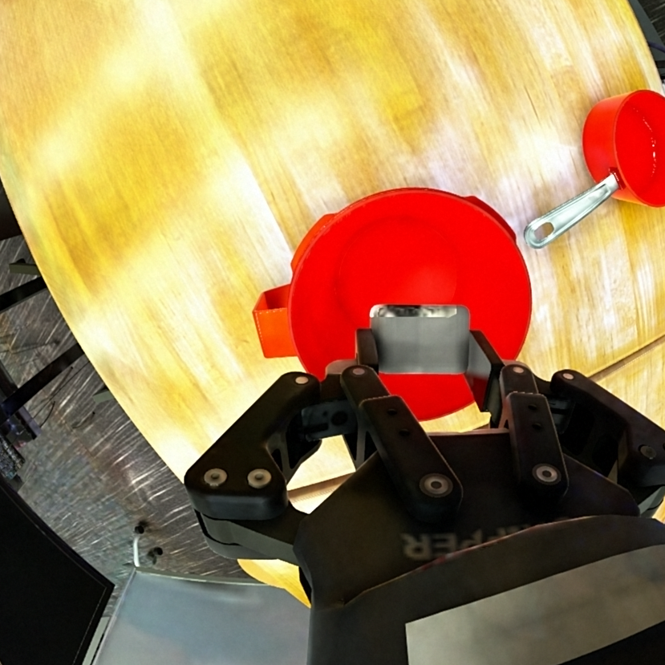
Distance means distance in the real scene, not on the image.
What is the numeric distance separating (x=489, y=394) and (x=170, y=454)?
0.34m

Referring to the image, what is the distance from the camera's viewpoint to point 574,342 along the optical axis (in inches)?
11.16

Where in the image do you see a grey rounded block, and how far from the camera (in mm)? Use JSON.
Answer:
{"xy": [444, 326], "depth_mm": 153}

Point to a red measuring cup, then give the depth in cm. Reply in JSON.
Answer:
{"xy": [647, 142], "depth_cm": 20.4}

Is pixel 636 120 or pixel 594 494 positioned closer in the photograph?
pixel 594 494

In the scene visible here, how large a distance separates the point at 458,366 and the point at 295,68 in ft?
0.73

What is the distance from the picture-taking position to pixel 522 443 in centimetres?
8.0

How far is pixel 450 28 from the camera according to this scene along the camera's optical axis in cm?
19.4

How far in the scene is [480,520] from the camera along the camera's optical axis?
0.221 ft

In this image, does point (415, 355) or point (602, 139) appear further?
point (602, 139)

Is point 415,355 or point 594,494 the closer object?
point 594,494

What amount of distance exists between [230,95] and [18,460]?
1154 millimetres

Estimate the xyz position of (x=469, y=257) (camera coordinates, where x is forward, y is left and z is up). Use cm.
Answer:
(24.6, -9.5, 5.2)

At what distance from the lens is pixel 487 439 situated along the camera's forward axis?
92mm

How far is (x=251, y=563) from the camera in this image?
0.93 metres

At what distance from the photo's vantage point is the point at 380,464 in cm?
8.6

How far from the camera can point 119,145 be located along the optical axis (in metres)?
0.24

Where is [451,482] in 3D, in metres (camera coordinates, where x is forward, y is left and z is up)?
(0.071, -0.024, -0.031)

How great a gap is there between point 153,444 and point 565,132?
0.47m
